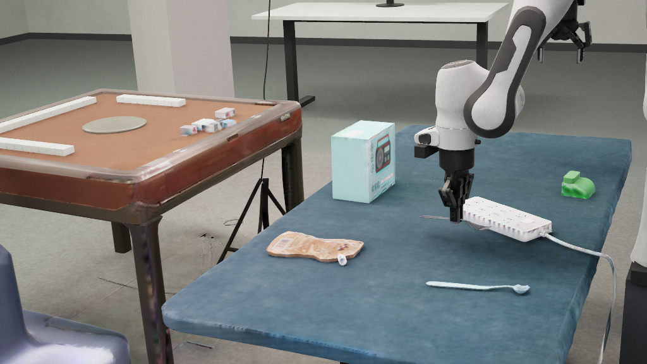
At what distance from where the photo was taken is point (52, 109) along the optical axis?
3.034 metres

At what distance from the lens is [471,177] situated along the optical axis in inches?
70.58

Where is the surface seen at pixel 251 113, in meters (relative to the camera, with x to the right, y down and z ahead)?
(-0.257, -0.246, 2.929)

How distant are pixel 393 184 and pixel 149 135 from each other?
36.76 inches

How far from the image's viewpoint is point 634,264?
5.233 feet

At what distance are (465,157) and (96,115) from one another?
1733 millimetres

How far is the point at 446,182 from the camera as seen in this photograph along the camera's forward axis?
1723 mm

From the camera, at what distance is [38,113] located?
2985 mm

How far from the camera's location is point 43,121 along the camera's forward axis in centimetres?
295.6

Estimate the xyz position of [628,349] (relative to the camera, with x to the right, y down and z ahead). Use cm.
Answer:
(61.2, 33.6, 163.7)

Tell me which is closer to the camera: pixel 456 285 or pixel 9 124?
pixel 456 285

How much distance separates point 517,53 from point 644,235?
0.436m

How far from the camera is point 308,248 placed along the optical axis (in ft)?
5.804

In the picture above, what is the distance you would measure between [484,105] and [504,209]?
16.56 inches

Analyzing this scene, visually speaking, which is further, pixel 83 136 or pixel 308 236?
pixel 83 136

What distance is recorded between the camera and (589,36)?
2.022 metres

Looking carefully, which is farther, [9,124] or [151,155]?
[9,124]
